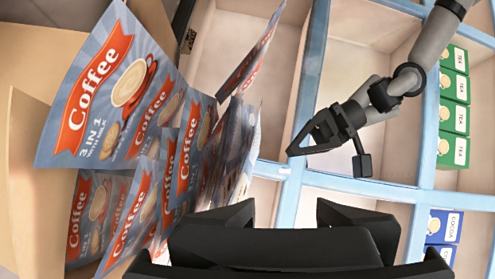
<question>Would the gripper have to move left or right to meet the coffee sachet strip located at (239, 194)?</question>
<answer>Left.</answer>
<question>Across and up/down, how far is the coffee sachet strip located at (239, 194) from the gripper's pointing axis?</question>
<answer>Left: 3.9 cm; down: 2.7 cm.</answer>
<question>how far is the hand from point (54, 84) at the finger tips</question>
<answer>25.7 cm.</answer>
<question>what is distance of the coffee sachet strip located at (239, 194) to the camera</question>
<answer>24.6 cm.</answer>
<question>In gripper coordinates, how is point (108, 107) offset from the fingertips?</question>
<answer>Left: 15.0 cm; up: 5.3 cm; forward: 5.6 cm.</answer>
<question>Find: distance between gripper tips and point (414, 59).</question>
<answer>41.8 cm.</answer>
